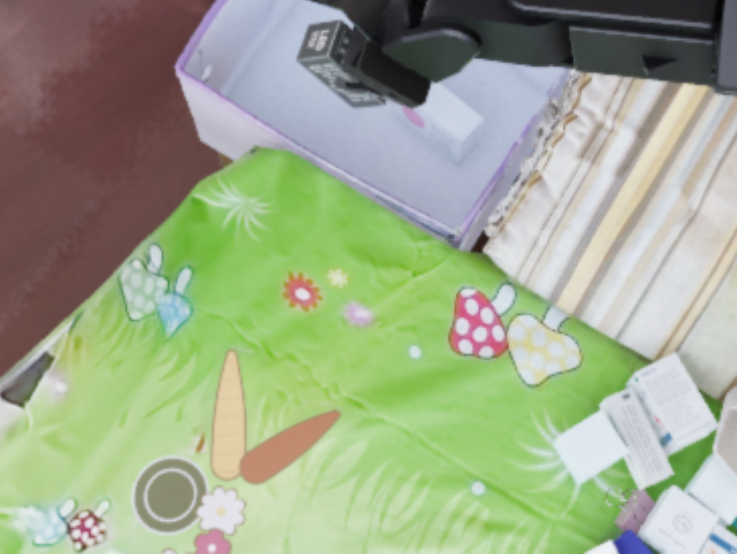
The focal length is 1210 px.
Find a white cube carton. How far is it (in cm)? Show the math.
Location: (588, 451)
Opposite edges: (565, 462), (615, 431)
Size in pixels = sqrt((615 - 565)^2 + (462 - 431)^2) = 59 px
True size ≈ 4.7 cm
Depth = focal length * true size / size in pixels = 1210 * 4.7 / 59 = 96.4 cm
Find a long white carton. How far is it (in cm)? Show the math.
Location: (653, 468)
Opposite edges: (614, 394), (657, 482)
Size in pixels = sqrt((657 - 614)^2 + (482 - 394)^2) = 98 px
True size ≈ 7.4 cm
Depth = focal length * true size / size in pixels = 1210 * 7.4 / 98 = 91.4 cm
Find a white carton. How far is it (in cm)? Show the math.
Location: (669, 377)
Opposite edges: (649, 366), (693, 442)
Size in pixels = sqrt((693 - 649)^2 + (442 - 366)^2) = 88 px
True size ≈ 6.7 cm
Depth = focal length * true size / size in pixels = 1210 * 6.7 / 88 = 92.1 cm
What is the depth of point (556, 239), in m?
1.00
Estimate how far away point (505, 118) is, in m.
1.24
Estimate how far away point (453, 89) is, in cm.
125.4
